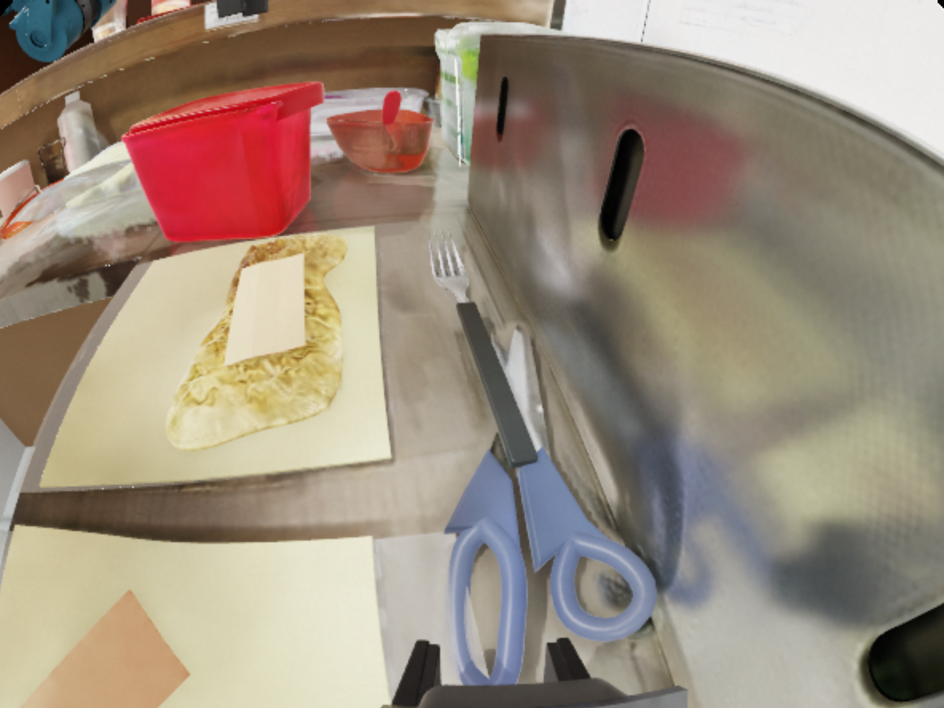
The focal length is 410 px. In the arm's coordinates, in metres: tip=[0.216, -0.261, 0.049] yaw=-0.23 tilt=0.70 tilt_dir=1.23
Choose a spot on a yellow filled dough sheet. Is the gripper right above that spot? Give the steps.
Yellow filled dough sheet: pixel (112, 423)
Going straight down, the gripper lands at: (485, 674)
Offset right in the picture ≈ -0.208 m
Offset up in the picture ≈ 0.092 m
Picture right, in the arm's axes = (cos(yaw), sin(yaw)) = (cos(-0.23), sin(-0.23)) = (0.974, -0.228)
Picture up, in the arm's axes = (-sin(yaw), cos(yaw)) = (0.228, 0.974)
Move = offset right × picture right + offset up × picture up = -0.208 × (0.974, -0.228) + 0.092 × (0.228, 0.974) = (-0.182, 0.137) m
Goal = tip + move = (0.216, -0.261) + (-0.182, 0.137) = (0.034, -0.124) m
Distance to move = √((-0.182)² + 0.137²) = 0.228 m
Lined up (within 0.02 m)? 0.228 ≥ 0.02, so no
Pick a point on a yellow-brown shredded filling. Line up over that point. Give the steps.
Yellow-brown shredded filling: pixel (227, 415)
Going straight down, the gripper lands at: (485, 674)
Offset right in the picture ≈ -0.124 m
Offset up in the picture ≈ 0.101 m
Picture right, in the arm's axes = (cos(yaw), sin(yaw)) = (cos(-0.23), sin(-0.23)) = (0.974, -0.228)
Picture up, in the arm's axes = (-sin(yaw), cos(yaw)) = (0.228, 0.974)
Move = offset right × picture right + offset up × picture up = -0.124 × (0.974, -0.228) + 0.101 × (0.228, 0.974) = (-0.098, 0.127) m
Goal = tip + move = (0.216, -0.261) + (-0.098, 0.127) = (0.118, -0.134) m
Distance to move = √((-0.098)² + 0.127²) = 0.160 m
Already lined up (within 0.02 m)? 0.160 ≥ 0.02, so no
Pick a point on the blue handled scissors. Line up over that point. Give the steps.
Blue handled scissors: pixel (565, 538)
Going straight down, the gripper lands at: (485, 674)
Offset right in the picture ≈ 0.031 m
Offset up in the picture ≈ 0.052 m
Picture right, in the arm's axes = (cos(yaw), sin(yaw)) = (cos(-0.23), sin(-0.23)) = (0.974, -0.228)
Picture up, in the arm's axes = (-sin(yaw), cos(yaw)) = (0.228, 0.974)
Move = offset right × picture right + offset up × picture up = 0.031 × (0.974, -0.228) + 0.052 × (0.228, 0.974) = (0.042, 0.044) m
Goal = tip + move = (0.216, -0.261) + (0.042, 0.044) = (0.258, -0.217) m
Distance to move = √(0.042² + 0.044²) = 0.061 m
Already lined up (within 0.02 m)? 0.061 ≥ 0.02, so no
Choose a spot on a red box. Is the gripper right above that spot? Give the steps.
Red box: pixel (216, 166)
Going straight down, the gripper lands at: (485, 674)
Offset right in the picture ≈ -0.213 m
Offset up in the picture ≈ 0.285 m
Picture right, in the arm's axes = (cos(yaw), sin(yaw)) = (cos(-0.23), sin(-0.23)) = (0.974, -0.228)
Picture up, in the arm's axes = (-sin(yaw), cos(yaw)) = (0.228, 0.974)
Move = offset right × picture right + offset up × picture up = -0.213 × (0.974, -0.228) + 0.285 × (0.228, 0.974) = (-0.142, 0.326) m
Goal = tip + move = (0.216, -0.261) + (-0.142, 0.326) = (0.074, 0.065) m
Distance to move = √((-0.142)² + 0.326²) = 0.356 m
Lined up (within 0.02 m)? 0.356 ≥ 0.02, so no
